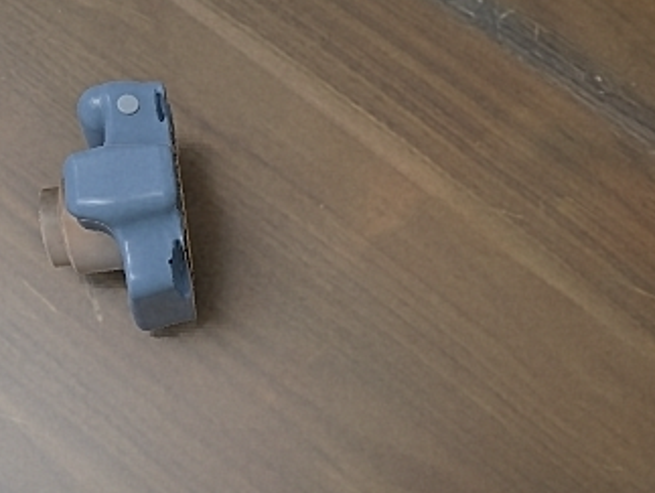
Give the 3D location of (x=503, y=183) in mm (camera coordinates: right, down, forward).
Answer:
(72, -25, 327)

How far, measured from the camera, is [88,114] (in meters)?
0.266

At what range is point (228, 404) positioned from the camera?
0.278 meters

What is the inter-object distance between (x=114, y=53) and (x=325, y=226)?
11.7 cm

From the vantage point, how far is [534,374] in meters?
0.297

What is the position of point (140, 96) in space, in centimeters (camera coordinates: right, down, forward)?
(-6.5, -5.1, 26.8)

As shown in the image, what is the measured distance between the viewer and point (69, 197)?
239 mm

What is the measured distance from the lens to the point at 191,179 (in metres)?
0.310

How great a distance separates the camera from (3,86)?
1.035 feet

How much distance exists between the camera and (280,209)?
0.310 m

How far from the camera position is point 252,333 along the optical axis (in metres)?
0.289

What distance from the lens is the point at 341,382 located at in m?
0.287

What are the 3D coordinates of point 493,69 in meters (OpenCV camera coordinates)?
(0.071, -0.075, 0.347)
